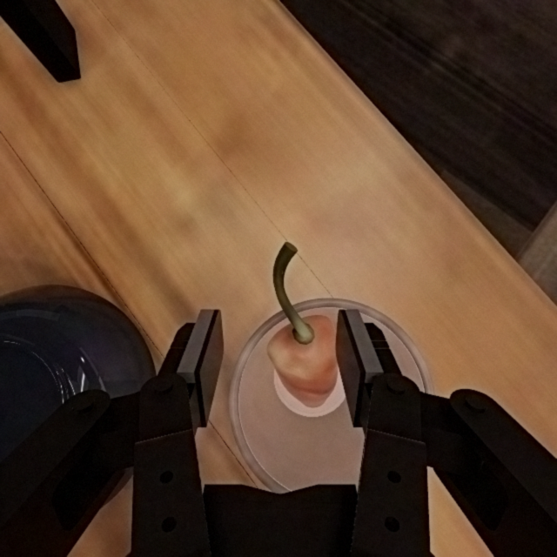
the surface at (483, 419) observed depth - 3.5 inches
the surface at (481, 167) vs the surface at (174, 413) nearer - The surface at (174, 413)
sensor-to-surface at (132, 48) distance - 14.5 inches
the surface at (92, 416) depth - 3.5 inches
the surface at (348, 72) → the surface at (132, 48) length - 28.0 inches
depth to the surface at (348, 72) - 36.7 inches
